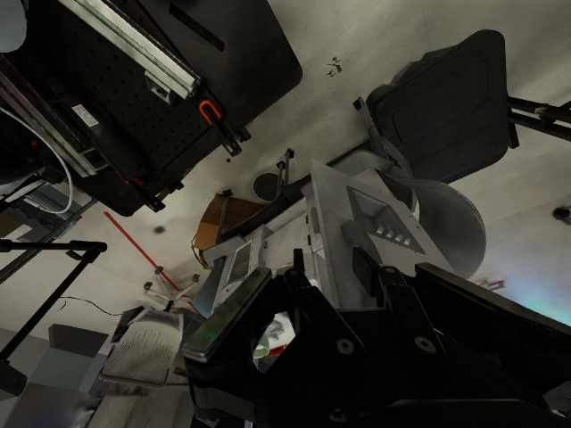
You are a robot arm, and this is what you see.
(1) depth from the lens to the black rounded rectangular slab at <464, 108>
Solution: Approx. 79.0 cm
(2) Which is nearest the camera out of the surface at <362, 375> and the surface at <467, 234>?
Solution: The surface at <362, 375>
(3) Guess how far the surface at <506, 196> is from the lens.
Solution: Approx. 139.7 cm
